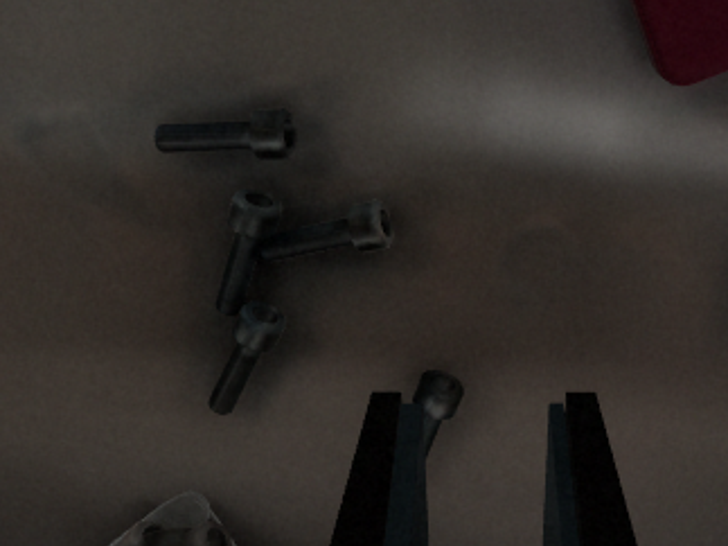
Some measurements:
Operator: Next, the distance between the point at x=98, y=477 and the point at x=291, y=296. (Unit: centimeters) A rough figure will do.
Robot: I get 6 cm.
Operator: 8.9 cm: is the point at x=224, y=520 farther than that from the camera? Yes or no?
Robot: yes
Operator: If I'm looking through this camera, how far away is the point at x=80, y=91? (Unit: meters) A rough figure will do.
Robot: Depth: 0.19 m.
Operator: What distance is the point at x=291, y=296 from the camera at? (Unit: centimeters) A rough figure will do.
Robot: I'd say 20 cm.
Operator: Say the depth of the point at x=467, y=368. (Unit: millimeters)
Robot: Approximately 197 mm.
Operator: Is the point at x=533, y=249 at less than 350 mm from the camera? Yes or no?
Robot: yes
